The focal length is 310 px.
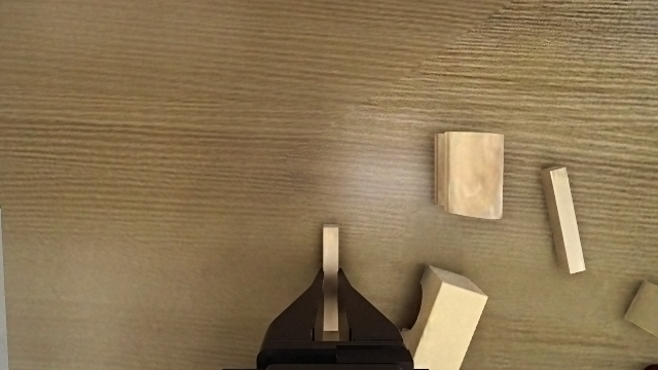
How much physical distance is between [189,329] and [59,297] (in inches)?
3.57

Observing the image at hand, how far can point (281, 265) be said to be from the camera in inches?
8.30

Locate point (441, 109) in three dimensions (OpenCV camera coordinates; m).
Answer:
(0.072, -0.048, 0.200)

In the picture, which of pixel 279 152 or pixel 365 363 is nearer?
pixel 365 363

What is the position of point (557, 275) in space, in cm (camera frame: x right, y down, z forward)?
(15.4, 6.1, 21.2)

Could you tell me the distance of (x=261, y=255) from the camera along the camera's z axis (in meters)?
0.210

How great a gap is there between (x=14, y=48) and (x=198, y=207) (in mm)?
149

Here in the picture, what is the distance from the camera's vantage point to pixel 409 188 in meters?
0.205

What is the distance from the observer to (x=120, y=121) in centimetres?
20.1

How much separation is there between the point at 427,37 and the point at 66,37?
0.737 ft

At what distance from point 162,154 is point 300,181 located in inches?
3.57

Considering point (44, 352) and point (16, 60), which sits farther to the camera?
point (44, 352)

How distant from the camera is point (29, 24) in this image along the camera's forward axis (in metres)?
0.194

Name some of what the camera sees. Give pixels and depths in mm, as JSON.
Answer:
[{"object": "wooden stick", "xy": [573, 245], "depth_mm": 199}, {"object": "light wooden round topped block", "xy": [462, 181], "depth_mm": 177}]

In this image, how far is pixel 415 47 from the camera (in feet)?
0.642

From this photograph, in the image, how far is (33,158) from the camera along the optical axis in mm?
203

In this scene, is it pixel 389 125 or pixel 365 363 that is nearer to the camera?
pixel 365 363

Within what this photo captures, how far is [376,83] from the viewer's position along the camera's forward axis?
198 mm
